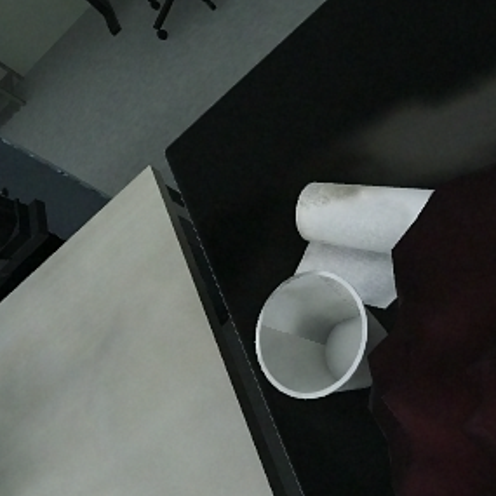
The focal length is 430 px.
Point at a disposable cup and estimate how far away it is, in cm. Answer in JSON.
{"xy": [329, 322], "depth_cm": 32.6}
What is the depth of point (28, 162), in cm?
115.9
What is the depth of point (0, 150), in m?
1.099
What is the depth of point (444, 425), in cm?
16.8
